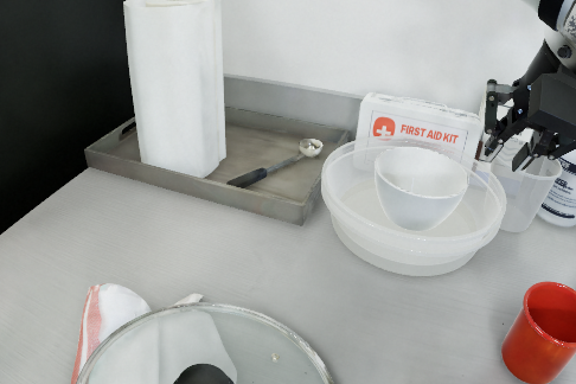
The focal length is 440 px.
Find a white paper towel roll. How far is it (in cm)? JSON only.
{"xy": [186, 83], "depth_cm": 61.3}
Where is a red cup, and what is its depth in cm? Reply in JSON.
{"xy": [548, 309], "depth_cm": 40.7}
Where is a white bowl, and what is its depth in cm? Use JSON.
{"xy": [402, 180], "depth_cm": 61.9}
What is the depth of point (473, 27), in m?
0.62
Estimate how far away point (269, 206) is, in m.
0.62
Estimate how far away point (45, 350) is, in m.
0.42
